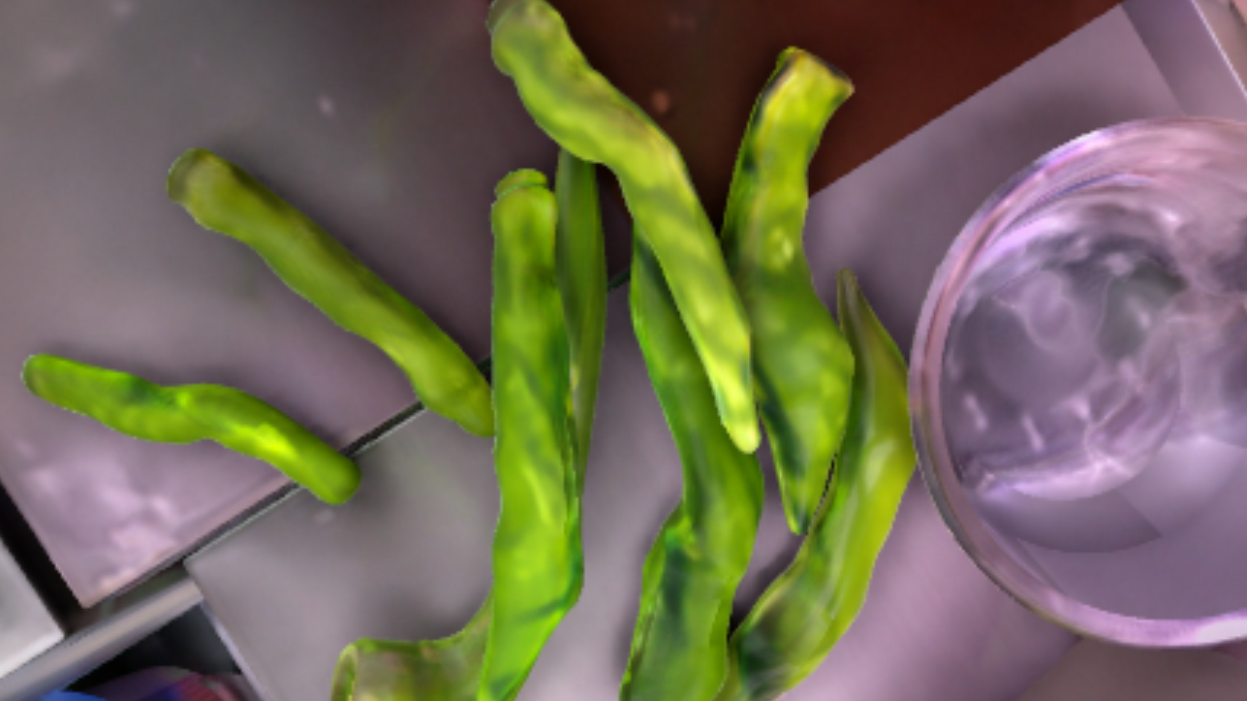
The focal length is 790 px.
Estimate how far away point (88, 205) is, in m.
0.350
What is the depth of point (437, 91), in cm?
34.8
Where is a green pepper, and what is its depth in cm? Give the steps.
Location: (527, 571)
Edges: (529, 671), (544, 174)
Size in pixels = √((544 - 529)² + (671 - 174)²) = 497 px
Physical size ≈ 19.6 cm
Distance from the camera = focal length × physical size / size in pixels = 790 × 19.6 / 497 = 31.2 cm
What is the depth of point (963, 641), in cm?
35.9
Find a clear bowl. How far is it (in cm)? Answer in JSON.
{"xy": [1190, 429], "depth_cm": 34.6}
